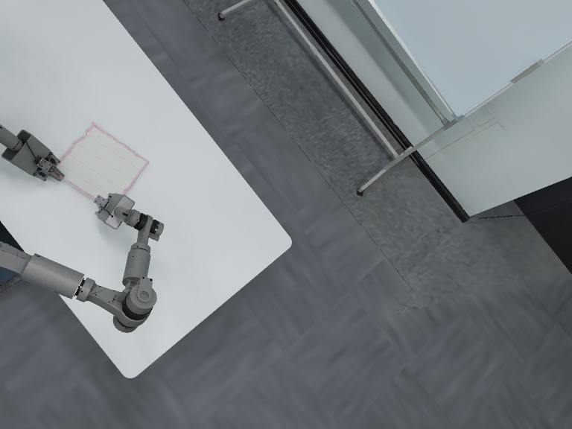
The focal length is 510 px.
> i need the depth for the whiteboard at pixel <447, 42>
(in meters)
2.06 meters
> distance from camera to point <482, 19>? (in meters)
1.94 meters
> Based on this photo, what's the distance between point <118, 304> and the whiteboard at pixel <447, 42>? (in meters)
1.66 meters
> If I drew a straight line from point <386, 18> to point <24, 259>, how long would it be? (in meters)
1.76 meters
